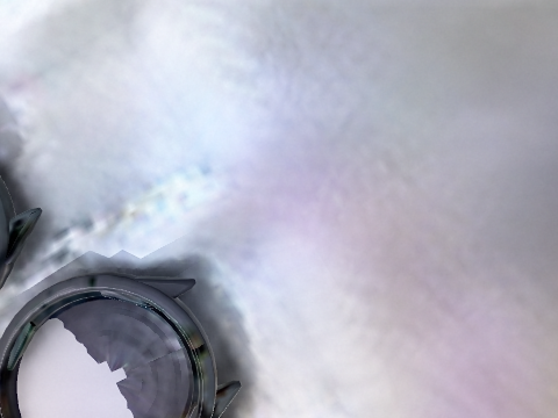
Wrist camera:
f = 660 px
Q1. what is distance of the black component at column 0, row 224 to the camera
Reply in plain English.
A1. Somewhere near 12.8 cm.

Q2. Let me know the depth of the spot at pixel column 309, row 322. Reply in plain English.
A2. The spot at pixel column 309, row 322 sits about 13.7 cm away.

Q3. depth of the spot at pixel column 485, row 243
Reply in plain English.
A3. Roughly 13.2 cm.

Q4. Estimate the camera's range to the spot at pixel column 343, row 117. Reply in plain English.
A4. It's roughly 13.2 cm from the lens.

Q5. how far away is the spot at pixel column 450, row 66 from the camera in this shot
Reply in plain English.
A5. Its depth is about 13.2 cm.

Q6. What's the range from the camera to the spot at pixel column 503, row 167? Reply in plain English.
A6. 13.2 cm from the camera.

Q7. Is the separation between the spot at pixel column 21, row 373 and the camera under 30 cm?
A7. Yes

